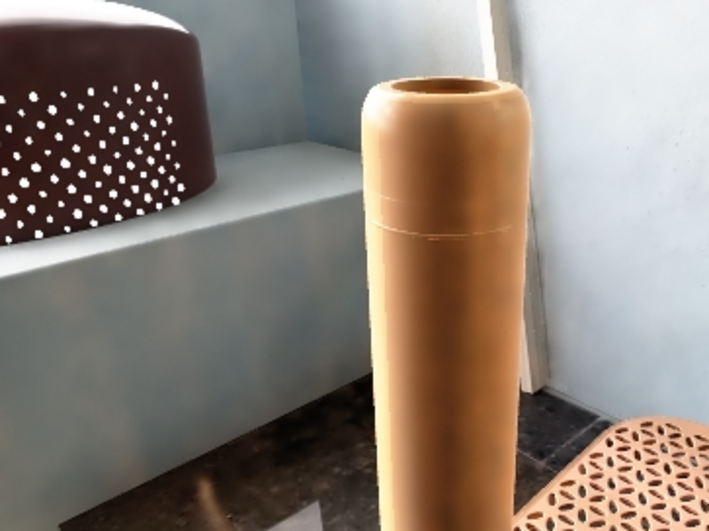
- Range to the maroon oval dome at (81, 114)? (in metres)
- About 0.707 m.
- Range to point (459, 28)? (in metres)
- About 0.830 m.
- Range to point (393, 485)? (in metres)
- About 0.161 m.
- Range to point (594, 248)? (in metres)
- About 0.742 m.
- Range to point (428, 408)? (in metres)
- About 0.144 m.
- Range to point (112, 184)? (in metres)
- About 0.745 m.
